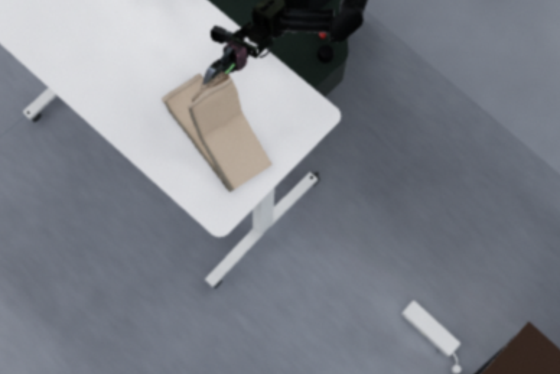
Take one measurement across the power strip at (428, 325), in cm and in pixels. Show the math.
True size ≈ 27.2 cm
Endpoints: (409, 304), (457, 358)
Size in pixels = √((457 − 409)² + (358 − 304)²) = 72 px
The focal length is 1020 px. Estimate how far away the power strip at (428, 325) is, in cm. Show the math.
Depth = focal length × true size / size in pixels = 1020 × 27.2 / 72 = 385.3 cm
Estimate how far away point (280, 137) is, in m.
3.36
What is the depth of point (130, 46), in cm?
345.1
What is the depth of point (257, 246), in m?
4.02
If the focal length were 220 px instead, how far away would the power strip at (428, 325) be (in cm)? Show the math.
Depth = focal length × true size / size in pixels = 220 × 27.2 / 72 = 83.1 cm
